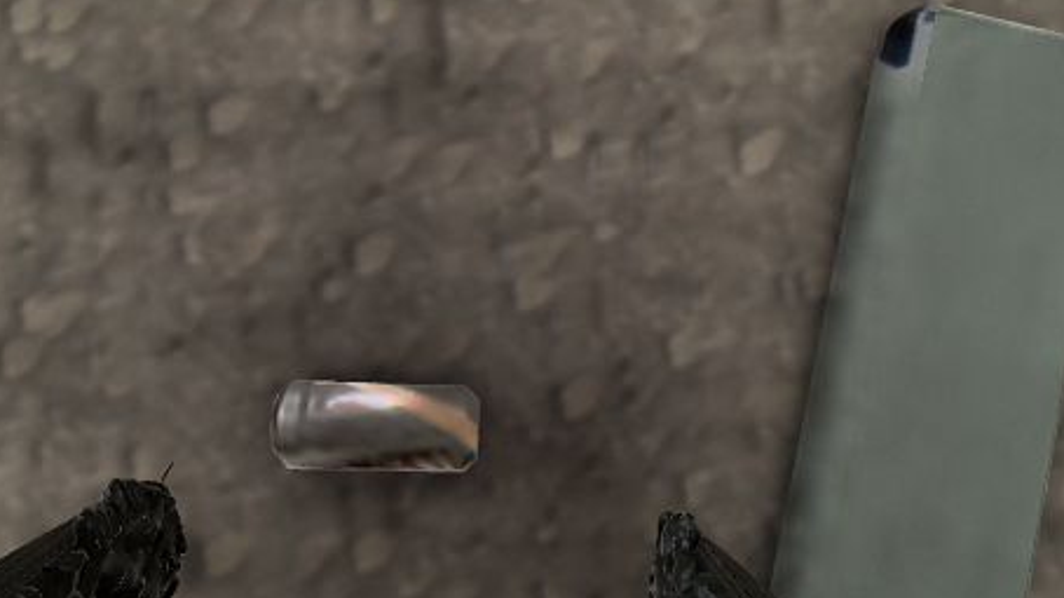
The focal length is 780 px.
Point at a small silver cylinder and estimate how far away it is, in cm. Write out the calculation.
Location: (401, 418)
Opposite edges: (270, 424), (477, 430)
Size in the image = √((477 − 270)² + (430 − 424)²) = 207 px
Physical size ≈ 3.7 cm
Distance = focal length × physical size / size in the image = 780 × 3.7 / 207 = 13.9 cm
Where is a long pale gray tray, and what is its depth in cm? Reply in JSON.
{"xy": [1015, 155], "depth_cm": 14.6}
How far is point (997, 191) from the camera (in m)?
0.145
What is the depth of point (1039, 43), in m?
0.147
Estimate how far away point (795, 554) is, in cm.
14.6
